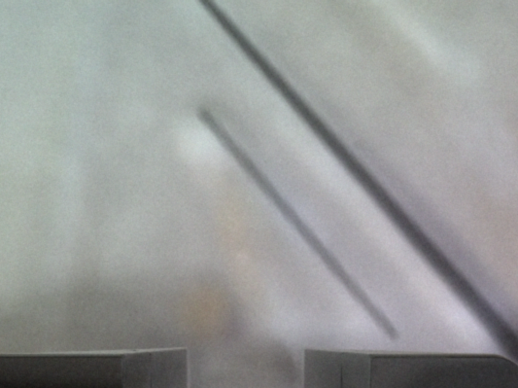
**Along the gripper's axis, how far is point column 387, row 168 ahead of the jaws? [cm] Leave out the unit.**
2.4

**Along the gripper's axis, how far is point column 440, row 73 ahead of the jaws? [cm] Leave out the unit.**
3.4

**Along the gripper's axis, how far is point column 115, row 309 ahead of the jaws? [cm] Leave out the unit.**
0.9

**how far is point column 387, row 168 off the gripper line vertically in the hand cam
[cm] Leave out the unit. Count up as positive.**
5.1

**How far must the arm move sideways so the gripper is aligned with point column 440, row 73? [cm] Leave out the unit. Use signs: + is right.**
6.0

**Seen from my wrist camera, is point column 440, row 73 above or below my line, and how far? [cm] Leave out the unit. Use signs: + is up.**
7.9

